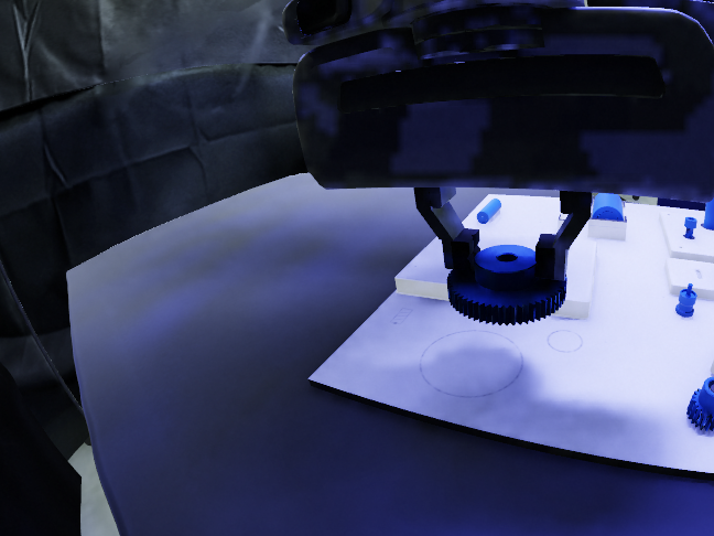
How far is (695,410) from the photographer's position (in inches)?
5.38

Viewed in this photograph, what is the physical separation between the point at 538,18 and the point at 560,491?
0.636 ft

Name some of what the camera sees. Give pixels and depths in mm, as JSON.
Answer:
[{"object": "large blue cylinder", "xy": [608, 202], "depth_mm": 329}]

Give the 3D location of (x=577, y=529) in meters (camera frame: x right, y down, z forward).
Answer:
(0.090, 0.107, 0.120)

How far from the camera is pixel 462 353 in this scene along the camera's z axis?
0.770 ft

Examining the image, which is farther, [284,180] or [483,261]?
[284,180]

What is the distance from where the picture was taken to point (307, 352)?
0.279 m

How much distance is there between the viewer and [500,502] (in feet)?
0.474

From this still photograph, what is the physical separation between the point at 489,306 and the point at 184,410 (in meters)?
0.205

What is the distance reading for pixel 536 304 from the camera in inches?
6.56

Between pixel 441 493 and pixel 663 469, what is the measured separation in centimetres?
10.6

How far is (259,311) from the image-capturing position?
13.72 inches

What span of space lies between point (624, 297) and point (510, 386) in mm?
129

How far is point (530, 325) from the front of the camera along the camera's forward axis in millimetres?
244

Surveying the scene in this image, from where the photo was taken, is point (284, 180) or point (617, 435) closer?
point (617, 435)

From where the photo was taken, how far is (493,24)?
118 mm

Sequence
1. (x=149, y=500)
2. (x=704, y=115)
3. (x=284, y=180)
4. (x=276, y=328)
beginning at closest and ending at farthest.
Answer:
1. (x=704, y=115)
2. (x=149, y=500)
3. (x=276, y=328)
4. (x=284, y=180)

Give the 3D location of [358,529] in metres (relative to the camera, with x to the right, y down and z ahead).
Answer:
(0.000, 0.113, 0.147)
